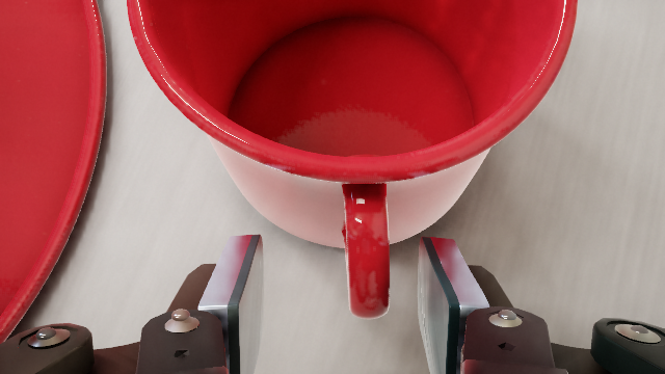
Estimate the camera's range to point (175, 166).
About 8.2 inches
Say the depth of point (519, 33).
About 6.3 inches
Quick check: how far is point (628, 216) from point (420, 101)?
About 2.8 inches
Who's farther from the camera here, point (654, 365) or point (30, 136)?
Point (30, 136)
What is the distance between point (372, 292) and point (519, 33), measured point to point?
About 2.9 inches
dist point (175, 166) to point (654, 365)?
About 6.1 inches
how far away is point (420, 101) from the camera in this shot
About 8.3 inches
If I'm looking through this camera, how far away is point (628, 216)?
About 7.9 inches
